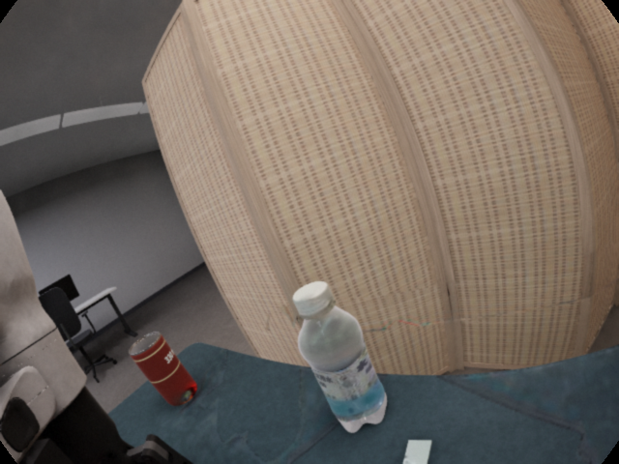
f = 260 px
What's the camera-distance offset of the red can located at [163, 362] beyond the clear bottle located at [321, 348] (millimeters)? Format: JSON
Answer:
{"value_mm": 122}
What is the depth value of the point at [322, 43] (millimeters)? Format: JSON
Answer:
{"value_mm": 624}
What distance is the point at [384, 340] from the camera at (millimeters)? Format: JSON
Answer:
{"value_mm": 826}
Estimate depth: the point at [400, 368]. Report lengths in millimeters. Format: JSON
Answer:
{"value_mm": 864}
What distance is there between the clear bottle located at [321, 348] and the red can located at [163, 362] (millimeters)? Format: JSON
Answer:
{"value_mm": 280}
Which one is closer to the lens, the point at [342, 170] or the point at [397, 333], in this image? Format: JSON
Answer:
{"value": "point at [342, 170]"}
